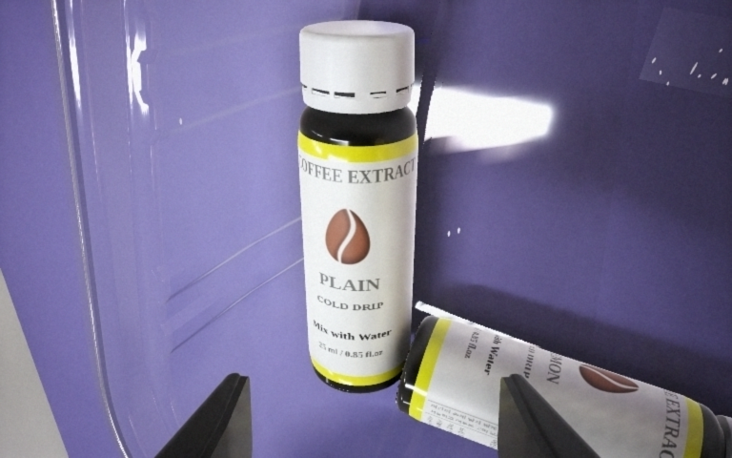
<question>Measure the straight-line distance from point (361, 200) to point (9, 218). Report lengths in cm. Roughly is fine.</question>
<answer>Around 13 centimeters.</answer>
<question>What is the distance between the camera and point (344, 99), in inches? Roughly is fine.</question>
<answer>Estimated at 4 inches.</answer>
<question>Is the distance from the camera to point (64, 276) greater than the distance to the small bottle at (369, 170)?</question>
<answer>yes</answer>
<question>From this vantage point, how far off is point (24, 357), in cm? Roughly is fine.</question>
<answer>Approximately 23 centimeters.</answer>
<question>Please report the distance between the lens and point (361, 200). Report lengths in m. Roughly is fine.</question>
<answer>Roughly 0.12 meters from the viewpoint.</answer>
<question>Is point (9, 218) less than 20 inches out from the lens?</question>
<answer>yes</answer>
